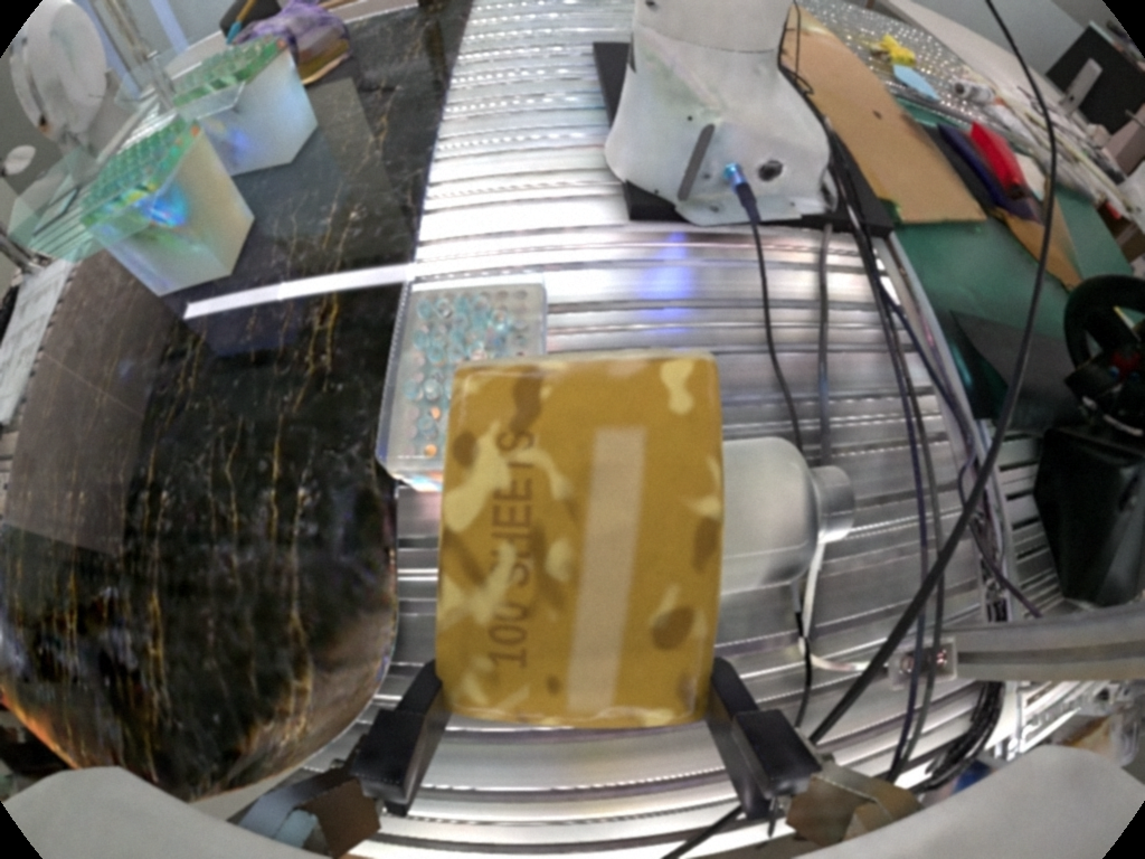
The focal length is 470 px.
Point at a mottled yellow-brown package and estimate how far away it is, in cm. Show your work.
Pixel: (554, 479)
Opposite edges: (439, 532), (723, 541)
Apparent size = √((723 − 439)² + (541 − 532)²) = 284 px
True size ≈ 8.3 cm
Depth = focal length × true size ÷ apparent size = 470 × 8.3 ÷ 284 = 13.7 cm
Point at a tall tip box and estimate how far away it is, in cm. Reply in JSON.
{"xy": [209, 93], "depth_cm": 26.0}
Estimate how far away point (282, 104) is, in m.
0.36
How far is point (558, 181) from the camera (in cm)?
38.1
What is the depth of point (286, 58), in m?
0.33
